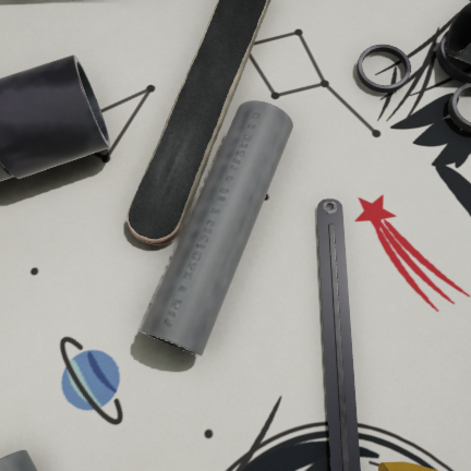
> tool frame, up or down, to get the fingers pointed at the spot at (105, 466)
Down
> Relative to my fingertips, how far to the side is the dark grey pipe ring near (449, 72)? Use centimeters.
Right by 9.0 centimeters
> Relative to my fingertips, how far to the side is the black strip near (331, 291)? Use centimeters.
Right by 3.5 centimeters
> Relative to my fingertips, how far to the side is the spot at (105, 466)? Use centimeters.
Left by 4.2 centimeters
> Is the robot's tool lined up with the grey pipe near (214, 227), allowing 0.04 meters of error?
Yes
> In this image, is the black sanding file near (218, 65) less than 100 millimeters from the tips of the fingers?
No
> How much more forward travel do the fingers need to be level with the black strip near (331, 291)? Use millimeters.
90 millimeters
